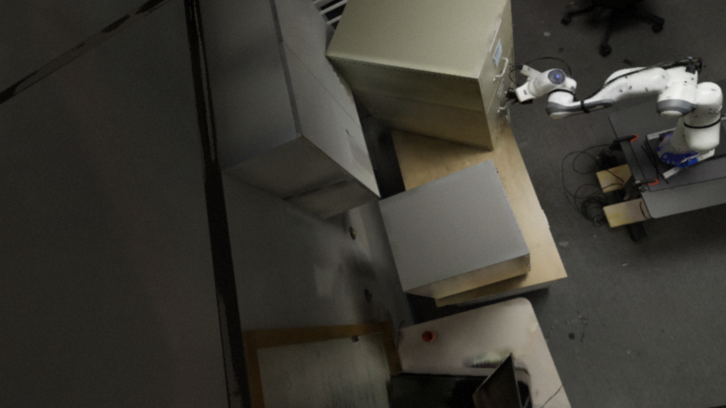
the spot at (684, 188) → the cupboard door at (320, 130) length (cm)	184
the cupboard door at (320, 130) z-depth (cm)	143
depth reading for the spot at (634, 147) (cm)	217
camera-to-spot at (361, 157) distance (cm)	185
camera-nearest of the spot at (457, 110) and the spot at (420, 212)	spot at (420, 212)
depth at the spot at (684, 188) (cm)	206
